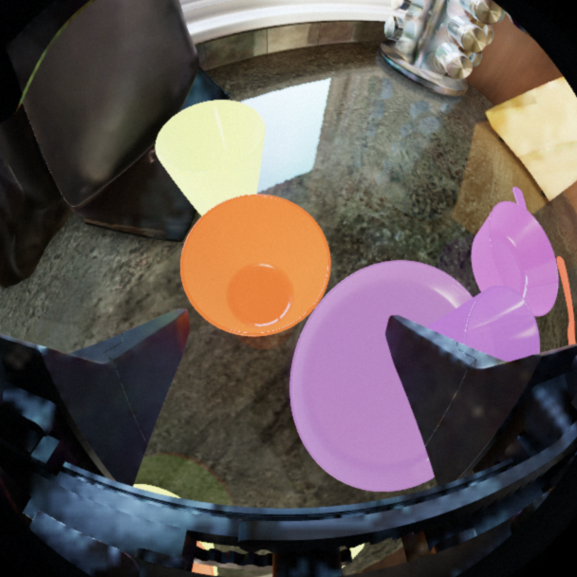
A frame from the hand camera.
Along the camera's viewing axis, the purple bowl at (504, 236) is 23.1 cm out.
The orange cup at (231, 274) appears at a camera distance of 20.8 cm.
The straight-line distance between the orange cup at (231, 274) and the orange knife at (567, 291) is 43.9 cm.
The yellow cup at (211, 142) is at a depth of 20.8 cm.
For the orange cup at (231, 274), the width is 7.6 cm.
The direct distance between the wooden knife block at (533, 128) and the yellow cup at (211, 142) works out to 45.6 cm.
